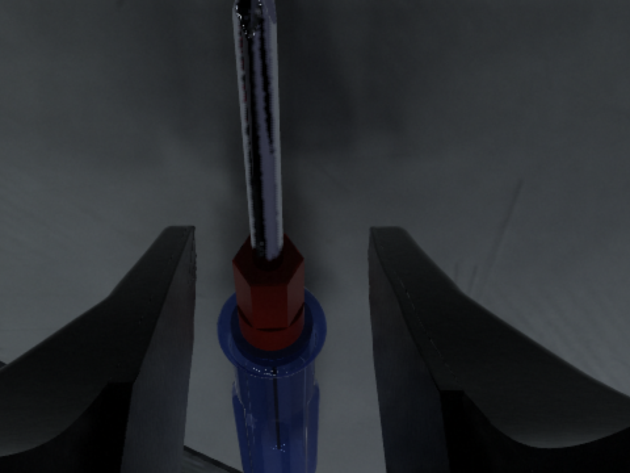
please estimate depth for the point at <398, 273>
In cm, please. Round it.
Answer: about 12 cm
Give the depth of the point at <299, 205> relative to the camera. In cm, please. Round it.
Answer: about 18 cm
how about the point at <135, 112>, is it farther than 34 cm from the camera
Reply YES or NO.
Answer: NO
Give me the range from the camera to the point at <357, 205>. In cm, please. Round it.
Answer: about 18 cm
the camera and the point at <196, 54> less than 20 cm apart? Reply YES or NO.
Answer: YES
